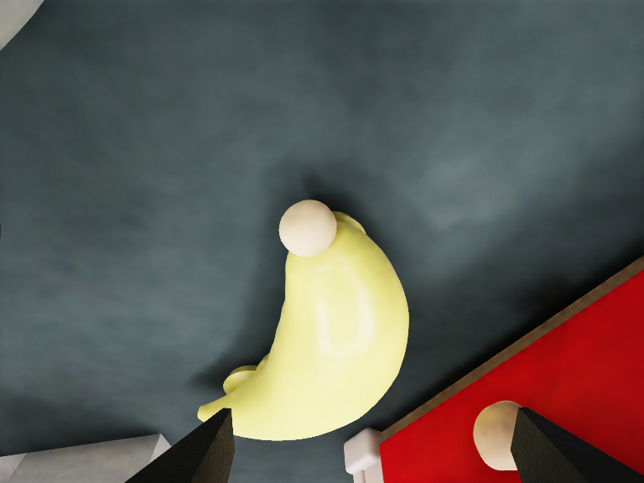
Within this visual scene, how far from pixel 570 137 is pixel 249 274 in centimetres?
8.5

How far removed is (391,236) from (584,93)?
0.054 metres

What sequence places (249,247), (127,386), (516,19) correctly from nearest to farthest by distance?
(516,19) → (249,247) → (127,386)

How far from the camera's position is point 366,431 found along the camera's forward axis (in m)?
0.194

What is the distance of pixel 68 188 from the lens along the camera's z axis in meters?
0.122

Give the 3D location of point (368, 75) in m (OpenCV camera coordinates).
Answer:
(0.009, -0.034, 0.107)

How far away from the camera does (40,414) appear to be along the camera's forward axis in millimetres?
183

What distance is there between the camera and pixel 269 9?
98 mm

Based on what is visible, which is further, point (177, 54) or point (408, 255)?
point (408, 255)

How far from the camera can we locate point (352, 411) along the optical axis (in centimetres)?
13.8

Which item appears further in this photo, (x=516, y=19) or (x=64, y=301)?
(x=64, y=301)

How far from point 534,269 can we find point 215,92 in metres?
0.097

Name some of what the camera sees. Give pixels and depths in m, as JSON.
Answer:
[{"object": "yellow banana", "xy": [335, 268], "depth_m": 0.115}]

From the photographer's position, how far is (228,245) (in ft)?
0.446

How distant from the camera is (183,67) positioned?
0.105m

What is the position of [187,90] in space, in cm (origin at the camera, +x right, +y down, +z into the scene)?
(-2.7, -3.1, 10.8)

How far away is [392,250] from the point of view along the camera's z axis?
0.139 m

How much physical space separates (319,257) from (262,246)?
0.026 metres
